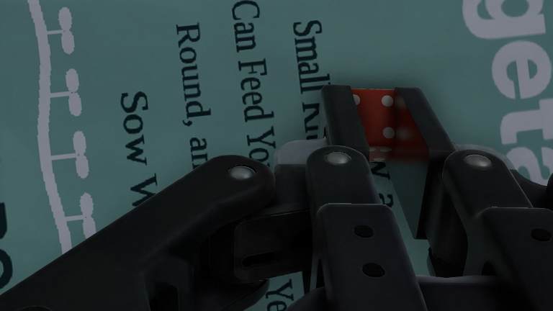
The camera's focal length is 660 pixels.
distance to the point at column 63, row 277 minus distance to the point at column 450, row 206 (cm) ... -3.6
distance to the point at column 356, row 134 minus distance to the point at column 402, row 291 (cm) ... 5.4
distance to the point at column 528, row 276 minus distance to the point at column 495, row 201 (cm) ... -2.3
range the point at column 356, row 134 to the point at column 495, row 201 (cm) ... 3.5
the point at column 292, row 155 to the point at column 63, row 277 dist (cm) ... 5.9
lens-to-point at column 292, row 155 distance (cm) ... 13.7
